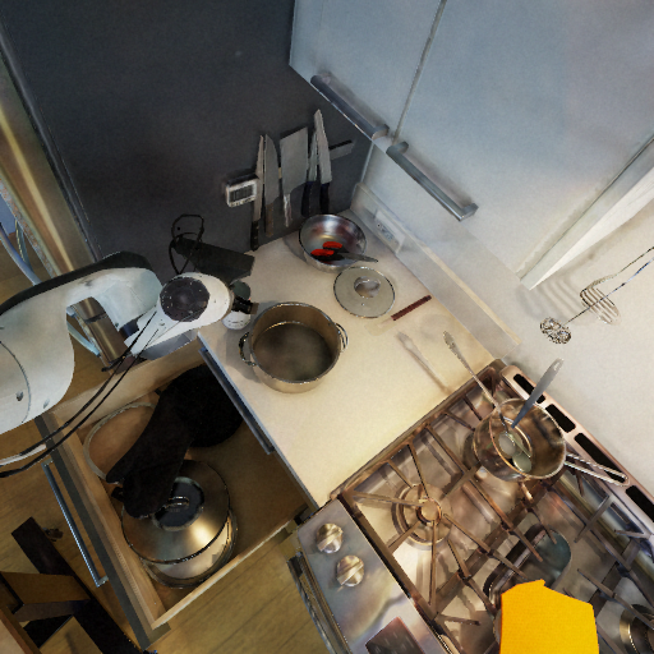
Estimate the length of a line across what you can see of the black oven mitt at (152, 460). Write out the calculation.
Actual size ≈ 35.1 cm
Edge pixels: (125, 508), (188, 398)
Size in pixels = √((188 − 125)² + (508 − 398)²) = 127 px
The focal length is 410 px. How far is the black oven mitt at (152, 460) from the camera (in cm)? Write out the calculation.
Depth = focal length × actual size / size in pixels = 410 × 35.1 / 127 = 113.3 cm
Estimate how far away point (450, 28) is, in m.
0.528
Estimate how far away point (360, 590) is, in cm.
80.0
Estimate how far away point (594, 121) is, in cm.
45.0
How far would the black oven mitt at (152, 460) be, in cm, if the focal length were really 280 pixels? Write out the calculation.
Depth = focal length × actual size / size in pixels = 280 × 35.1 / 127 = 77.4 cm
